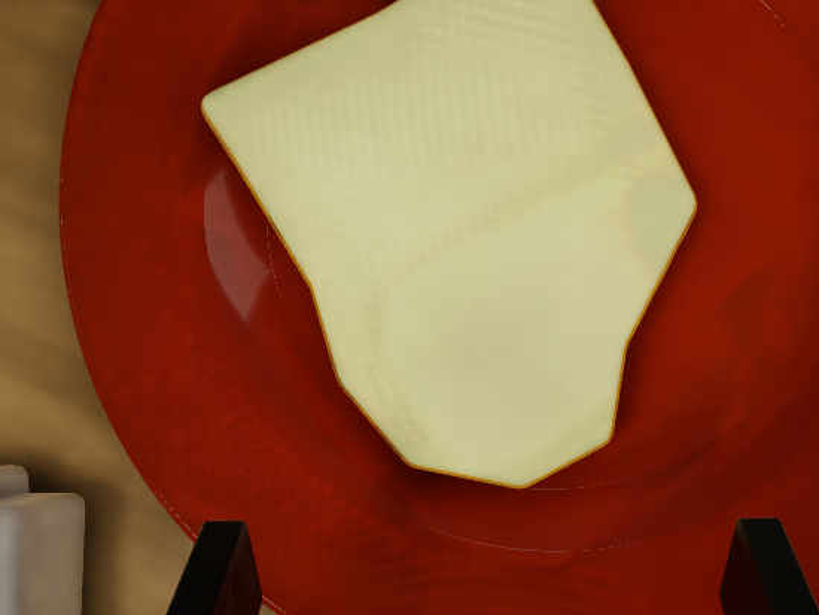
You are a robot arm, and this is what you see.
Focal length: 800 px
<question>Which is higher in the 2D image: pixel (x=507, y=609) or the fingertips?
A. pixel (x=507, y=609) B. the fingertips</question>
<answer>B. the fingertips</answer>
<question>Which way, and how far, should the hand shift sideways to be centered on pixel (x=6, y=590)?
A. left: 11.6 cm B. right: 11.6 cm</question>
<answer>A. left: 11.6 cm</answer>
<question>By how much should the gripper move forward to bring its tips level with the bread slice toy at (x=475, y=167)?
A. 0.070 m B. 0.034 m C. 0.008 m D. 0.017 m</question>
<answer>A. 0.070 m</answer>
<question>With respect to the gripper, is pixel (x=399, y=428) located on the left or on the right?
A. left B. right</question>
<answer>A. left</answer>
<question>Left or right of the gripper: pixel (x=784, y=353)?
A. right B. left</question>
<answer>A. right</answer>
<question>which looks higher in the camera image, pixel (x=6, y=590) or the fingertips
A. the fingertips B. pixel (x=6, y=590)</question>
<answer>A. the fingertips</answer>
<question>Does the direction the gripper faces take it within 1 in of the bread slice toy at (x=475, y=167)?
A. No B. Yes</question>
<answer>A. No</answer>
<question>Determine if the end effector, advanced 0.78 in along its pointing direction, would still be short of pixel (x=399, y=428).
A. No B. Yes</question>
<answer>B. Yes</answer>
